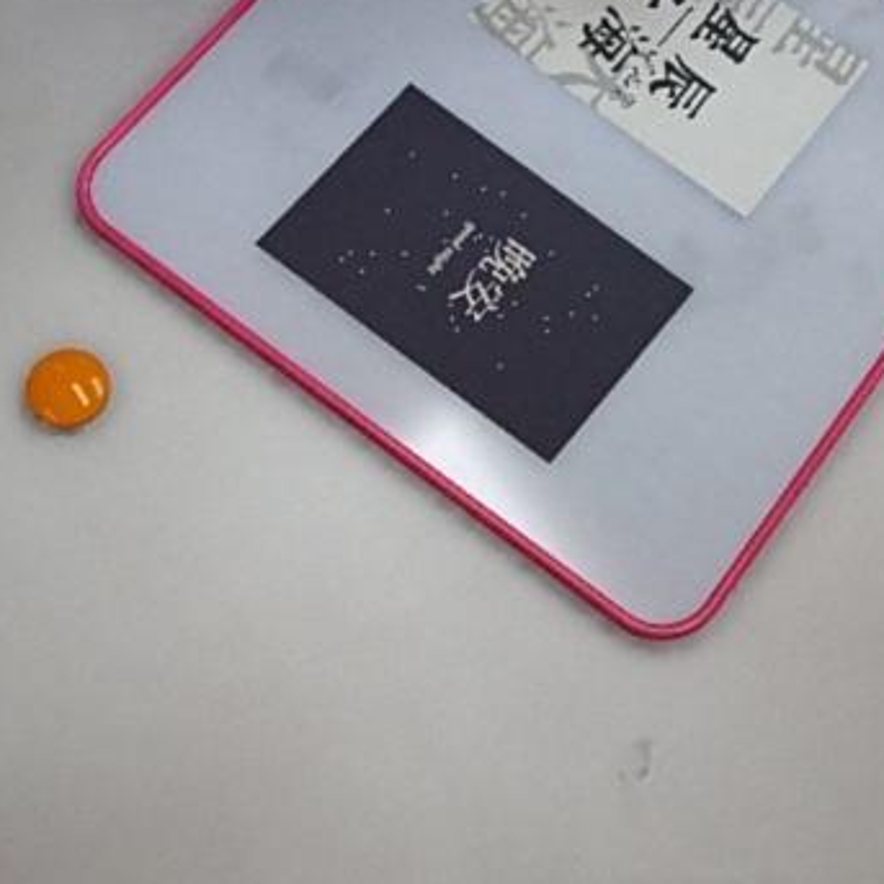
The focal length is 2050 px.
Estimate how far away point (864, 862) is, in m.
0.743
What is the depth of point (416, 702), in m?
0.741
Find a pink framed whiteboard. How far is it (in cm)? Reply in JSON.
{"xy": [751, 364], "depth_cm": 80.7}
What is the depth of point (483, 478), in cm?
77.1
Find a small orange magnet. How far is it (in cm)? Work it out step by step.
Location: (52, 387)
Edges: (26, 387), (110, 387)
Size in the image = 110 - 26 = 84 px
Real size ~ 3.0 cm
Distance from the camera = focal length * real size / size in the image = 2050 * 3.0 / 84 = 73.2 cm
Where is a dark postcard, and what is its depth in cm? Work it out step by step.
Location: (460, 238)
Edges: (334, 162), (621, 376)
Size in the image = sqrt((621 - 334)**2 + (376 - 162)**2) = 358 px
Real size ~ 14.2 cm
Distance from the camera = focal length * real size / size in the image = 2050 * 14.2 / 358 = 81.3 cm
